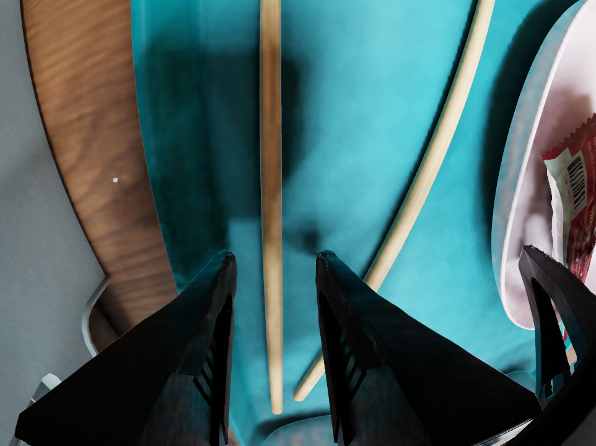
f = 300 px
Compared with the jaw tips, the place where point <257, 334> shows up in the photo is lower.
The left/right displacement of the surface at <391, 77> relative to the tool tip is 1.5 in to the right.
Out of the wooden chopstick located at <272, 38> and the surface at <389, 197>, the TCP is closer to the surface at <389, 197>.
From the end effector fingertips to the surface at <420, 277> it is 2.6 in.
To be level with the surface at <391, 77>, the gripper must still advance 0.6 in.
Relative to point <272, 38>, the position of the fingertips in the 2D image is lower.
